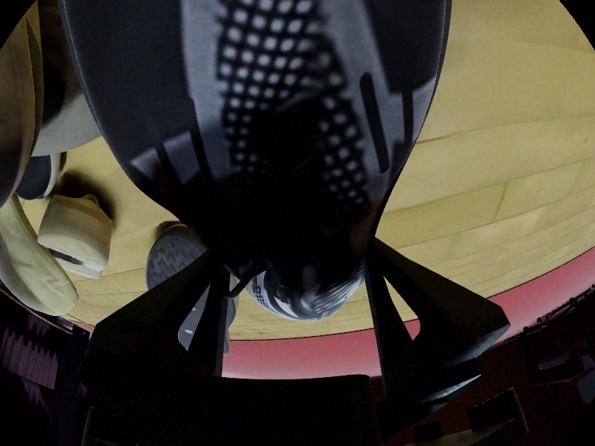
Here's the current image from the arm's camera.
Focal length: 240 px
**How close are the fingertips to the beige shoe at (x=63, y=234), distance-wise? Reply in plain English.**
The beige shoe at (x=63, y=234) lies roughly 6.9 inches from the fingertips.

